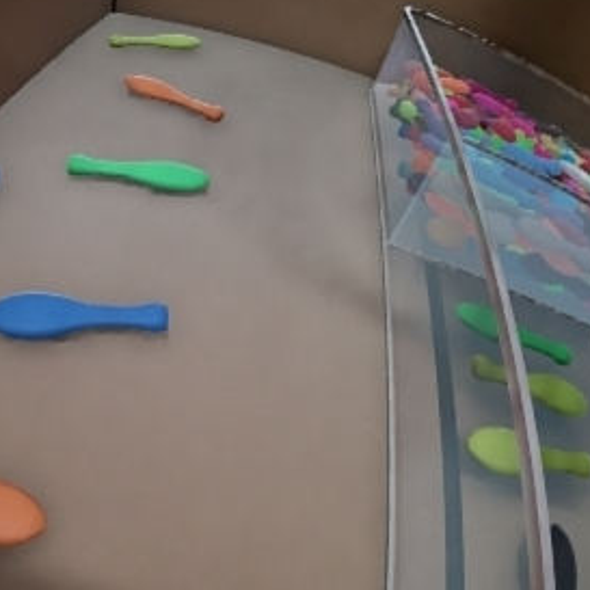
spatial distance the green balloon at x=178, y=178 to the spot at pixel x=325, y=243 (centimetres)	5.3
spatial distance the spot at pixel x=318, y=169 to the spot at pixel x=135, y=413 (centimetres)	13.2
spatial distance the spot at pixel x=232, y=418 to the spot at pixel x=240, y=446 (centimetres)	0.8
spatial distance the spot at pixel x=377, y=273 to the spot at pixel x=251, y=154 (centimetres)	6.9
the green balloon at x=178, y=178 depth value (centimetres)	17.7
